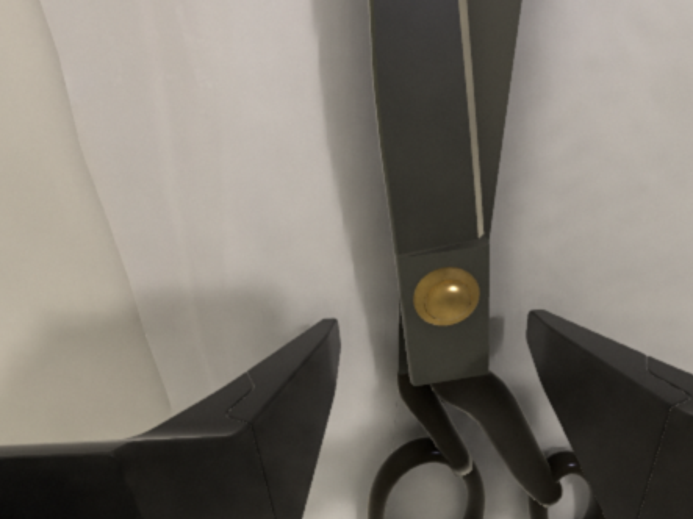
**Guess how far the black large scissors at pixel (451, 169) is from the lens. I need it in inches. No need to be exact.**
Approximately 3 inches.

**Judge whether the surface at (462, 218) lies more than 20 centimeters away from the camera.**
No

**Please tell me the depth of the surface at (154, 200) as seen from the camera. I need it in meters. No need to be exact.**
Its depth is about 0.12 meters.

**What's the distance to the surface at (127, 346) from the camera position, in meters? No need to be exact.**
0.14 meters, roughly.

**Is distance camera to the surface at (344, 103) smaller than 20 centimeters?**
Yes

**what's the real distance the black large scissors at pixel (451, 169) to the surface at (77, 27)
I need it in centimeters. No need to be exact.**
I'd say 10 centimeters.

